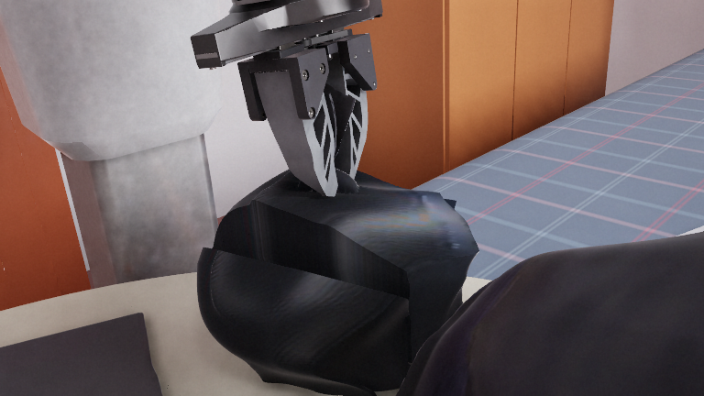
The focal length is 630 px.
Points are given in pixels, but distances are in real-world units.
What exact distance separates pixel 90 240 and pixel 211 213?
110mm

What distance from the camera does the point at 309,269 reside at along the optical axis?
0.354 metres

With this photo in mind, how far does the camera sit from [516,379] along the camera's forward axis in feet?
0.710

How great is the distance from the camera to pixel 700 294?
0.816 feet

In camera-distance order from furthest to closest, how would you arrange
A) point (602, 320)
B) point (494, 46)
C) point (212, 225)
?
point (494, 46)
point (212, 225)
point (602, 320)

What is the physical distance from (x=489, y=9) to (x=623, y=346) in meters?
2.060

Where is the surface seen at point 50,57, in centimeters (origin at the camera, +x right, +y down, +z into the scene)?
(-20.7, -9.7, 43.2)

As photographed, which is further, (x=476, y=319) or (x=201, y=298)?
(x=201, y=298)

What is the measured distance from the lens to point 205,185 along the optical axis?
55.1 centimetres

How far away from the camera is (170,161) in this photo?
1.717 feet

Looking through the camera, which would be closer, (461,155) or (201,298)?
(201,298)

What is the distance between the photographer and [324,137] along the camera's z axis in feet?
1.102

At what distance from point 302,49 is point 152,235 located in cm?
27.4

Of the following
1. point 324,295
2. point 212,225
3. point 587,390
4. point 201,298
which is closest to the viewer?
point 587,390

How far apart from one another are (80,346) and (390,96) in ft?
6.367

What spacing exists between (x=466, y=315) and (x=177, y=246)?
353 mm

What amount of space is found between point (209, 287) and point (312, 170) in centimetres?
8.3

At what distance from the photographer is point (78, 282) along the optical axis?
6.050 feet

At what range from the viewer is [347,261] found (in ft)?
1.109

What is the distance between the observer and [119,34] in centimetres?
44.8

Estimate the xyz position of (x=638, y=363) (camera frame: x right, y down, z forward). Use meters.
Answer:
(0.099, 0.057, 0.216)

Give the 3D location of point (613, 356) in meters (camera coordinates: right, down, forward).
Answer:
(0.092, 0.055, 0.220)

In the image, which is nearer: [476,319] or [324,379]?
[476,319]
